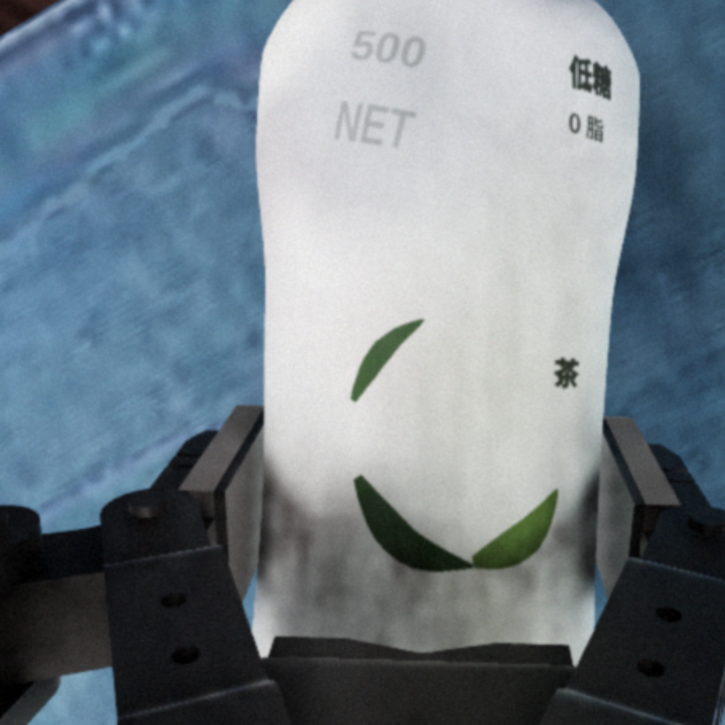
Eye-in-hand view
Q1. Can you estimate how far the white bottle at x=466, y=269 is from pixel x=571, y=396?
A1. 0.025 m

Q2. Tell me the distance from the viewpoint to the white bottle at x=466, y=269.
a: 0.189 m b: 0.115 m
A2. b

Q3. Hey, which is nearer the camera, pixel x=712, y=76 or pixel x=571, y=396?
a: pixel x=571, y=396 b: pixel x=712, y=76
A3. a

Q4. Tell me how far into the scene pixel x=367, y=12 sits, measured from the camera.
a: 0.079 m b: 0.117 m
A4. b

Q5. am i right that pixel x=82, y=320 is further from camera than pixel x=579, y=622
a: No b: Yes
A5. b

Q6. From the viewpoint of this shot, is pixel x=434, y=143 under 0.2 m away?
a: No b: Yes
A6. b

